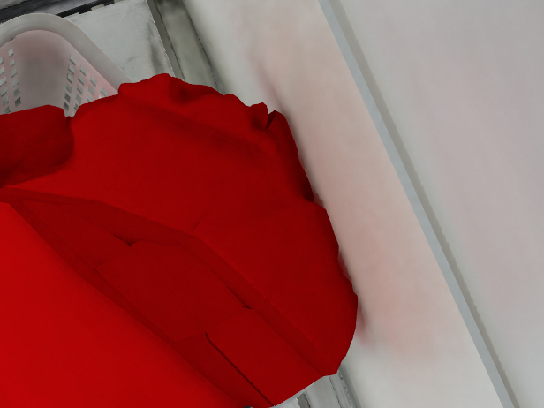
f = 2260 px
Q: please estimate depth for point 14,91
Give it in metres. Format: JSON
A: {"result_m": 1.71}
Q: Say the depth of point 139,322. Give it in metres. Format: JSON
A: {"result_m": 1.61}
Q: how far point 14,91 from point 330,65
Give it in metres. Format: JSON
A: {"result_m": 0.57}
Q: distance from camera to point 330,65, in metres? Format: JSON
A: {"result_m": 1.19}
